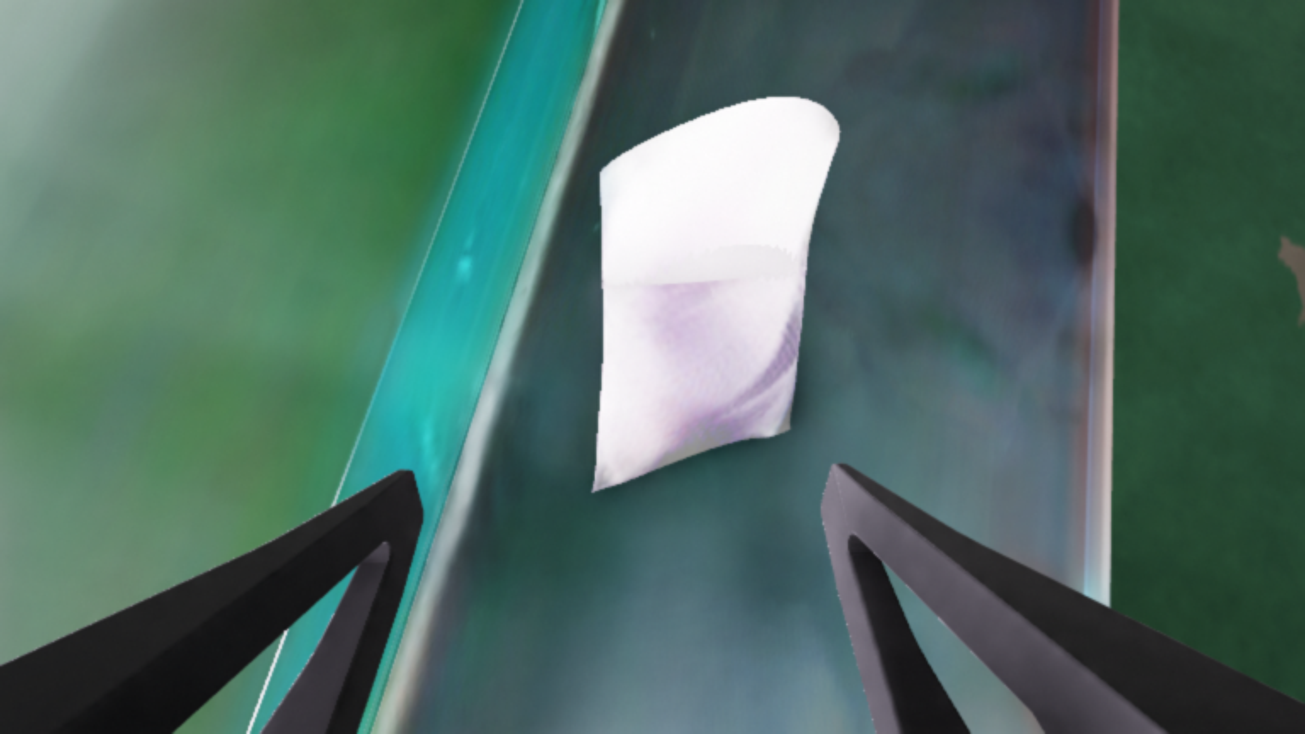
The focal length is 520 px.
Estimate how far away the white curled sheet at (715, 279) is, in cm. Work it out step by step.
True size ≈ 13.4 cm
Edges: (711, 448), (720, 109)
Apparent size = √((720 - 711)² + (448 - 109)²) = 339 px
Depth = focal length · true size / apparent size = 520 · 13.4 / 339 = 20.6 cm
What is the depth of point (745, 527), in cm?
23.6
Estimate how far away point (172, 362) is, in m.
0.25
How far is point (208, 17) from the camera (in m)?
0.30
